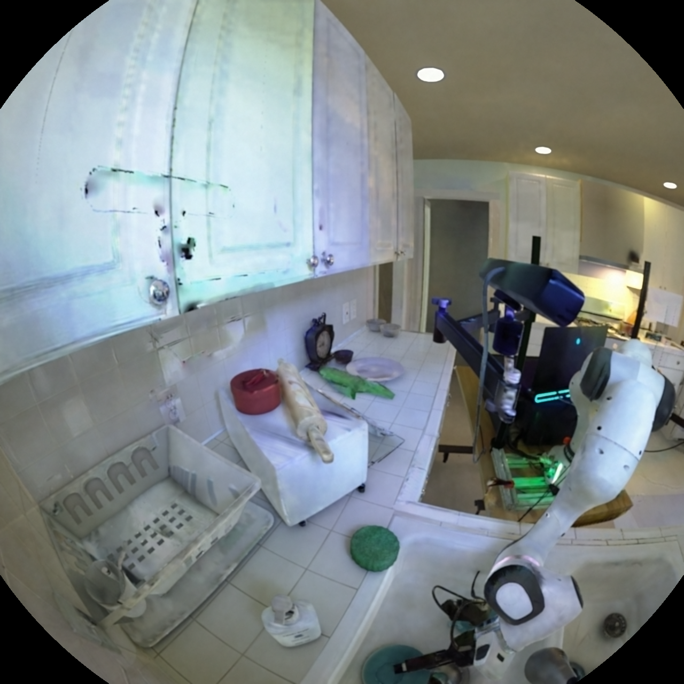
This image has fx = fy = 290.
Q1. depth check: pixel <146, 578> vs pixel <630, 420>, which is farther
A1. pixel <146, 578>

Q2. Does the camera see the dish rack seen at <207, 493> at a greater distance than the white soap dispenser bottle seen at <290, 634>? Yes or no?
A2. yes

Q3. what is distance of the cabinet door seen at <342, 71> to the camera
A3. approximately 23.5 inches

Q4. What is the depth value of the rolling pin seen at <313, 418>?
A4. approximately 20.1 inches

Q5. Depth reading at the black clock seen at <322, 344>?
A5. approximately 50.3 inches

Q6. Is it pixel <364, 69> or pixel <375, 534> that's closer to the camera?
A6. pixel <375, 534>

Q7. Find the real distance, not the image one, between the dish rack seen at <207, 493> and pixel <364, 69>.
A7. approximately 56.4 inches

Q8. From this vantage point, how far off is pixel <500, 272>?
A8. approximately 8.6 inches

